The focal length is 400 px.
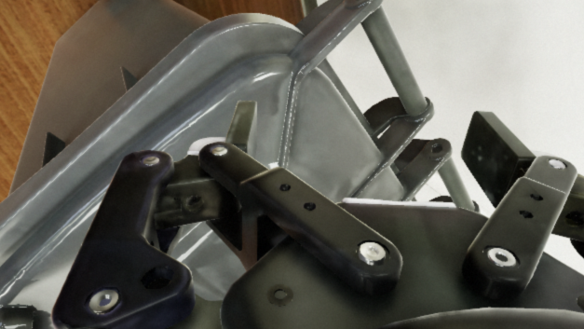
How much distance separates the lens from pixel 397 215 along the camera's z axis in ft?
0.32

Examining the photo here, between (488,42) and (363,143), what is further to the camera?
(488,42)

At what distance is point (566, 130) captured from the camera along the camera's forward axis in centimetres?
65.4

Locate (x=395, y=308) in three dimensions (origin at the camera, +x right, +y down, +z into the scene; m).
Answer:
(0.019, 0.027, 0.074)

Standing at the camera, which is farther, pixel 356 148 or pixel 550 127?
pixel 550 127

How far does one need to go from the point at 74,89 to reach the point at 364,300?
69.1 centimetres

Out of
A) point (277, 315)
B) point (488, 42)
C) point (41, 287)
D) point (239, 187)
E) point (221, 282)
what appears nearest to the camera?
point (277, 315)

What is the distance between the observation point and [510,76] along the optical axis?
71.1cm

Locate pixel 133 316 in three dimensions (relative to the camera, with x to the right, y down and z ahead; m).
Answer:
(-0.028, 0.026, 0.069)

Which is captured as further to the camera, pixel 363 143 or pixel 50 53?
pixel 50 53

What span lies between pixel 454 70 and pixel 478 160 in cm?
76.2

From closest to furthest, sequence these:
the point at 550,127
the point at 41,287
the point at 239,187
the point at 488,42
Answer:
the point at 239,187 < the point at 41,287 < the point at 550,127 < the point at 488,42

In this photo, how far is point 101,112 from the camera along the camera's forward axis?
1.622 ft

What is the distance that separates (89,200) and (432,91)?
81.7 centimetres

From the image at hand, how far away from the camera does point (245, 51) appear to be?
0.33m

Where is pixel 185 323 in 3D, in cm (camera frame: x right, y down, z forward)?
(-2.1, 3.1, 7.7)

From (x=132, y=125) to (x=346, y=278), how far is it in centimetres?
28.6

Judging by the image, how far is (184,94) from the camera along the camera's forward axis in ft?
1.07

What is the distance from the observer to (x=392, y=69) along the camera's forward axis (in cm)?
37.6

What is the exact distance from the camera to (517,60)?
0.68 metres

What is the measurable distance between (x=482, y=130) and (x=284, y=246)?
101 millimetres

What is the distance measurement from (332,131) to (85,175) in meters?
0.21

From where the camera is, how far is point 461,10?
75.1 cm
